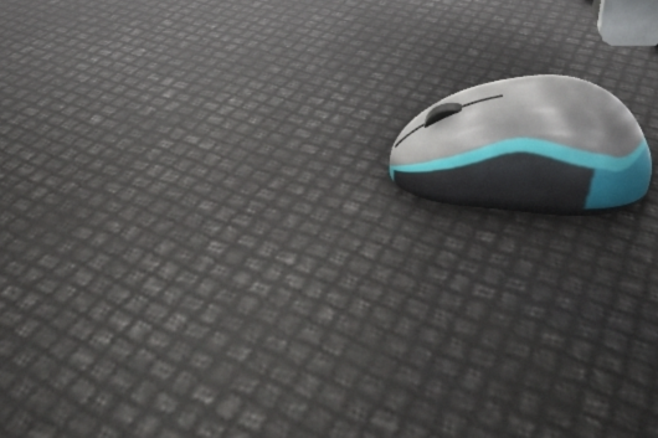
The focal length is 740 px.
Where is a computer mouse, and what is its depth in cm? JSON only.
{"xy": [577, 156], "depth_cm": 25.3}
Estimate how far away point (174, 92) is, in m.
0.350
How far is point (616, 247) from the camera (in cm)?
25.3
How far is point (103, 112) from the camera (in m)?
0.339
